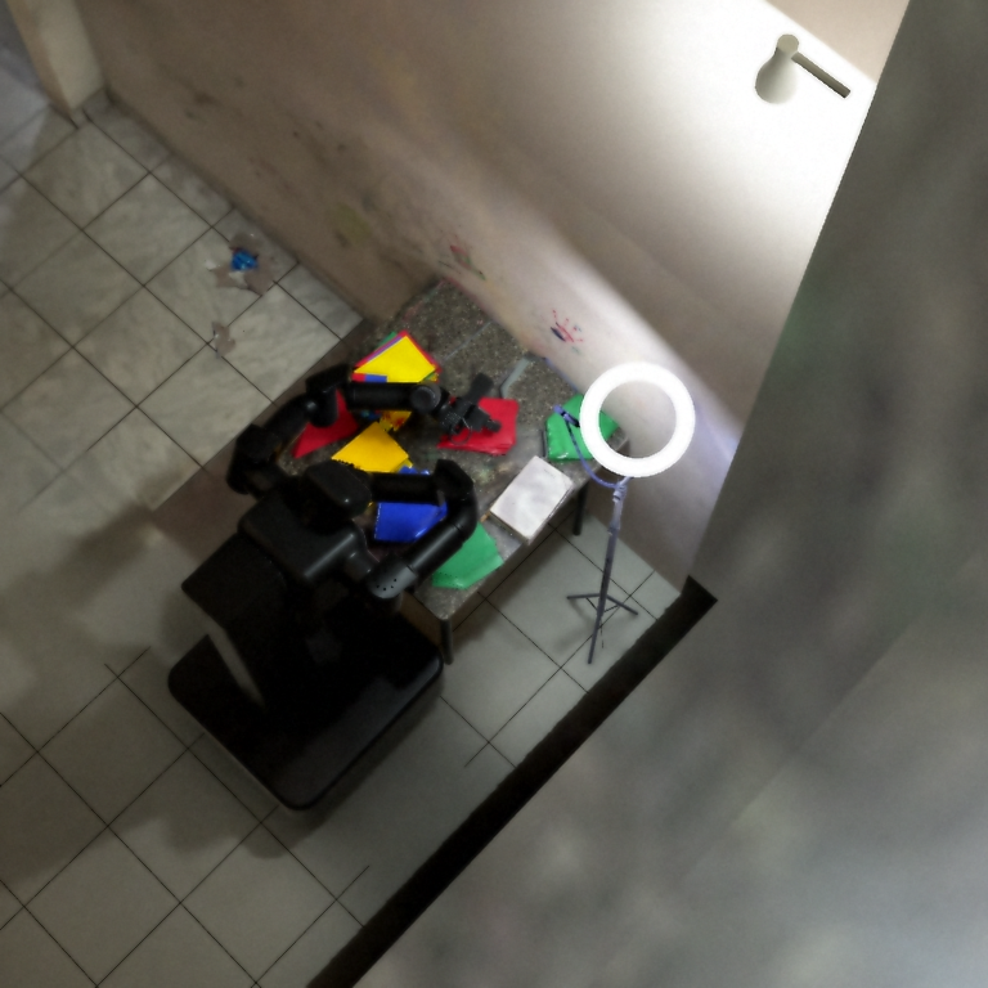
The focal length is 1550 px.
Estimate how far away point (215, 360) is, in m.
5.117
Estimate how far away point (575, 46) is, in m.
2.994
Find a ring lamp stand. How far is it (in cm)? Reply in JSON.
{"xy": [600, 386], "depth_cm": 366.8}
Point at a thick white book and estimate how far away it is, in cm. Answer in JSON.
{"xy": [548, 489], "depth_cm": 411.3}
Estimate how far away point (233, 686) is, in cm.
440.1
